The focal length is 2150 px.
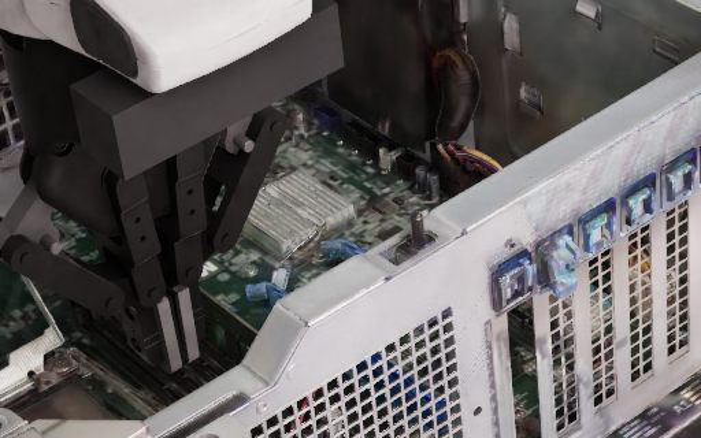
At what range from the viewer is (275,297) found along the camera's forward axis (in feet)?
2.975

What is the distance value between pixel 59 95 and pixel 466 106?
0.248 meters

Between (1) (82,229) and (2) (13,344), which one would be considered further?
(1) (82,229)

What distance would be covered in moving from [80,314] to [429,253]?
0.842ft

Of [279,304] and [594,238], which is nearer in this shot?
[279,304]

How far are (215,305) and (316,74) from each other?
184mm

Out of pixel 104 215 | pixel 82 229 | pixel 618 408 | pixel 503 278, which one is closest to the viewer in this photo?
pixel 503 278

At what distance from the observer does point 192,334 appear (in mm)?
833

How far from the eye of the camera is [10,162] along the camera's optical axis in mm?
1044

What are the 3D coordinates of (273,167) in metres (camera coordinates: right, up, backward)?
(-0.036, 0.024, -1.006)

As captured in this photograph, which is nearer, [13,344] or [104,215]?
[104,215]

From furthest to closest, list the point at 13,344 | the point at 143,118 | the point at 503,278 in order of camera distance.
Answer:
the point at 13,344 > the point at 503,278 > the point at 143,118

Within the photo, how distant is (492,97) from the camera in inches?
37.32

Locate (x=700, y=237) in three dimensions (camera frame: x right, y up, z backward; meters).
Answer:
(0.136, -0.007, -0.833)

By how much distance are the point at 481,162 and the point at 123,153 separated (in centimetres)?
28.6

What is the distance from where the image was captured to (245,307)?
3.034 feet

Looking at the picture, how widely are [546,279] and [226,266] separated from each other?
0.240 m

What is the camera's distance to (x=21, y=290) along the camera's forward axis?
0.948 m

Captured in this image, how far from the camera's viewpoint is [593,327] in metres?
0.884

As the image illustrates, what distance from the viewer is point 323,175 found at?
997mm

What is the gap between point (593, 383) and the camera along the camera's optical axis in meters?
0.830

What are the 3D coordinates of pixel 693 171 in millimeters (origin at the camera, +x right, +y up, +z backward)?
(123, 17, -770)

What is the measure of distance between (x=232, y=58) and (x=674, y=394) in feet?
0.903
